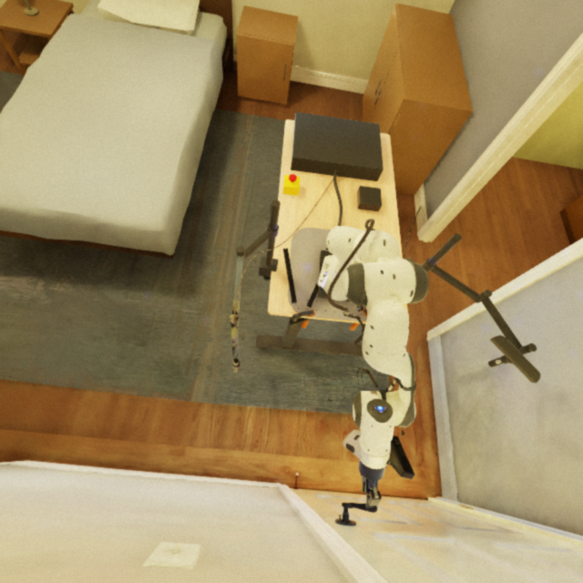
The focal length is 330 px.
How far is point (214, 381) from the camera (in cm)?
200.3
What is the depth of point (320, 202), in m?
1.714
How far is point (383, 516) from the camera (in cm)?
119.6
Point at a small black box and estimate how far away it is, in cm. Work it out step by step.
Position in the image: (366, 197)
Edge pixels: (357, 198), (381, 198)
Size in pixels = 381 − 357 = 24 px
Real size ≈ 12.6 cm
Depth = focal length × real size / size in pixels = 330 × 12.6 / 24 = 173.2 cm
